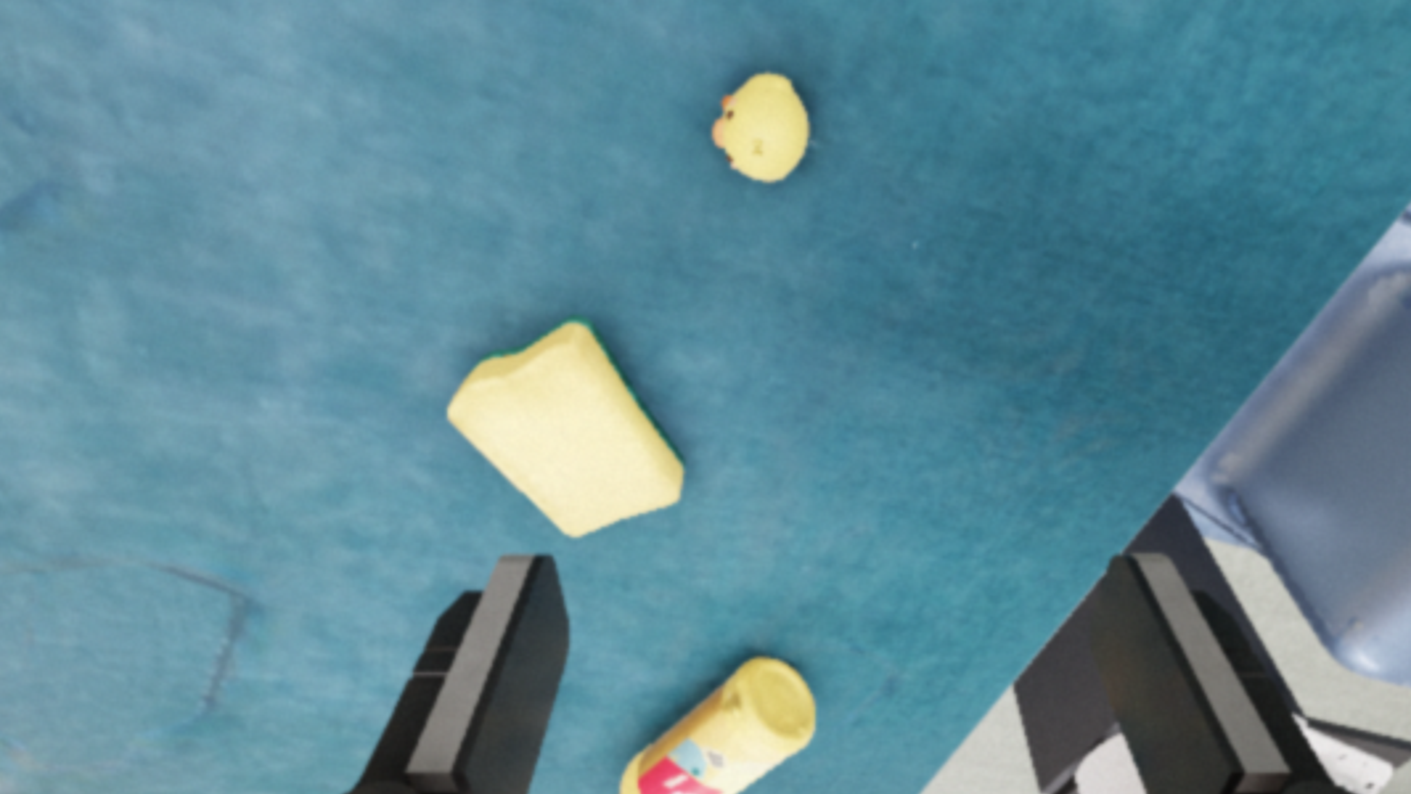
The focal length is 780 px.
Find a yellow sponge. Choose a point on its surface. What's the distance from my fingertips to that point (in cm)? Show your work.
Where the fingertips would meet: pixel (829, 567), depth ≈ 12.9 cm
Yellow sponge: pixel (591, 461), depth ≈ 36.9 cm
Ahead = object depth − fingertip depth = 36.9 − 12.9 = 24.0 cm
Right of the fingertips ≈ -10.1 cm
Down from the fingertips ≈ -0.5 cm
Straight-line distance = √(ahead² + right² + down²) = √(24.0² + (-10.1)² + (-0.5)²) = 26.0 cm
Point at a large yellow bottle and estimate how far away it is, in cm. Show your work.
Position in the image: (700, 774)
Edge pixels: (685, 717), (746, 788)
Apparent size = √((746 − 685)² + (788 − 717)²) = 94 px
Actual size ≈ 5.7 cm
Depth = focal length × actual size ÷ apparent size = 780 × 5.7 ÷ 94 = 47.3 cm
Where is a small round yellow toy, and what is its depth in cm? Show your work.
Position in the image: (755, 128)
Edge pixels: (738, 90), (791, 169)
Apparent size = √((791 − 738)² + (169 − 90)²) = 95 px
Actual size ≈ 3.3 cm
Depth = focal length × actual size ÷ apparent size = 780 × 3.3 ÷ 95 = 27.1 cm
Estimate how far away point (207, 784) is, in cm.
60.2
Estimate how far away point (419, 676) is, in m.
0.103
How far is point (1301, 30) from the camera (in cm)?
28.0
